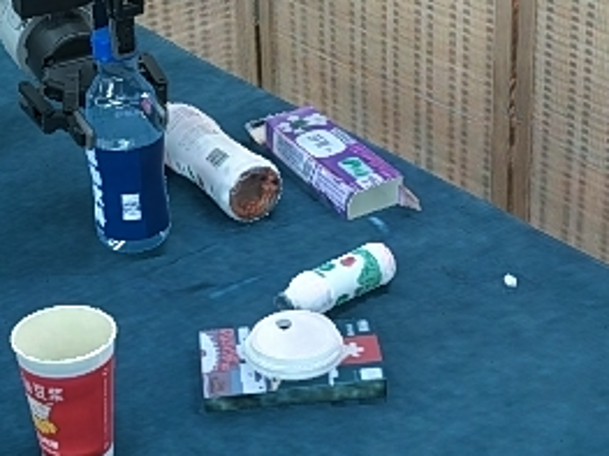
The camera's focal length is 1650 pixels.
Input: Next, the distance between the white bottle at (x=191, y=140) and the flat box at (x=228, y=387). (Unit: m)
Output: ~0.38 meters
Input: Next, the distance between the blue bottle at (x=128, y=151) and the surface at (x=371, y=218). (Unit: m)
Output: ~0.26 meters
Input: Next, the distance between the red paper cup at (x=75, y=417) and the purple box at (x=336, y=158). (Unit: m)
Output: ~0.51 meters
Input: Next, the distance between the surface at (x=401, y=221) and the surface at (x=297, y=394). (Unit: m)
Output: ~0.32 meters
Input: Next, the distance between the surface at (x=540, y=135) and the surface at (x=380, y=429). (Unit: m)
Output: ~0.82 meters
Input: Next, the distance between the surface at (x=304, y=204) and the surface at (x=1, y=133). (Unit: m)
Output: ~0.38 meters
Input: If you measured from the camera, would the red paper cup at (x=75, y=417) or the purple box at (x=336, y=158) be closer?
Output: the red paper cup
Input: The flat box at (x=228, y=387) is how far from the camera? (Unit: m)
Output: ~1.33 meters
